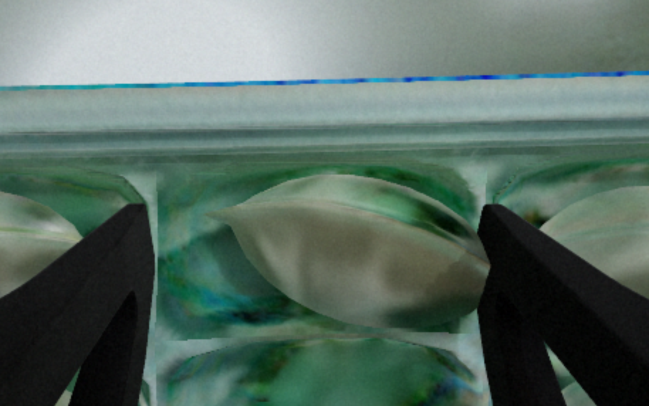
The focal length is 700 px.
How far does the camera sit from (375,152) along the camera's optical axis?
0.424 ft

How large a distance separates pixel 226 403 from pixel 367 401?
29mm

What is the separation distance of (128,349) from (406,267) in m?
0.05

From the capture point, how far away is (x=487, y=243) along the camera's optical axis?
0.370 feet

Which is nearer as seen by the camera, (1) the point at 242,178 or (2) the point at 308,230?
(2) the point at 308,230

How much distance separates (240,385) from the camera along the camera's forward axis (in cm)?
14.6

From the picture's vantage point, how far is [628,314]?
77 millimetres

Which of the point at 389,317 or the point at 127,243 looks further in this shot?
the point at 389,317

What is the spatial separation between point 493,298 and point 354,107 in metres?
0.04

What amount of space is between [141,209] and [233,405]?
56 mm

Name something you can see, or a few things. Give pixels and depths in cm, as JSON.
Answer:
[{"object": "dumpling", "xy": [419, 246], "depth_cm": 11.3}]

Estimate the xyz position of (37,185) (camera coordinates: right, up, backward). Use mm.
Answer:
(-59, 4, -140)

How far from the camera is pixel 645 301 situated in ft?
0.26

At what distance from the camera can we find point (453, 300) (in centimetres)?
11.8

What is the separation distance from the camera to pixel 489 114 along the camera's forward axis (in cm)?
11.5

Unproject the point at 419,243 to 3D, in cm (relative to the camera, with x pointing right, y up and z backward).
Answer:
(1.5, -0.6, -11.3)

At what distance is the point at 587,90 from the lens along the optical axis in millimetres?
115

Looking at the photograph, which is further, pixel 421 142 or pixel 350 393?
pixel 350 393
